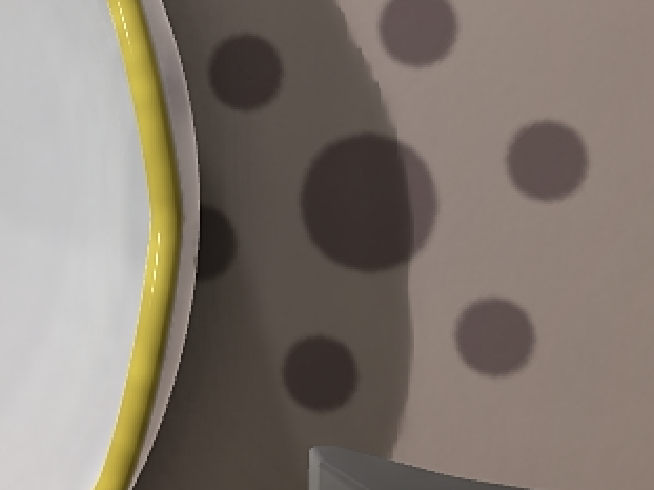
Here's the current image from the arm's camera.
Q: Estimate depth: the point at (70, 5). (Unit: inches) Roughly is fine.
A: 9
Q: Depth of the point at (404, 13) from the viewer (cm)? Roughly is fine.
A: 22
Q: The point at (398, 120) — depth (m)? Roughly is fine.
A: 0.22
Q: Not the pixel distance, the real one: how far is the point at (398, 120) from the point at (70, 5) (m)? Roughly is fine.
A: 0.05
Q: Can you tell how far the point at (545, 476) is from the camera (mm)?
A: 226
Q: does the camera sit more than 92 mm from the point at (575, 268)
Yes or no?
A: Yes
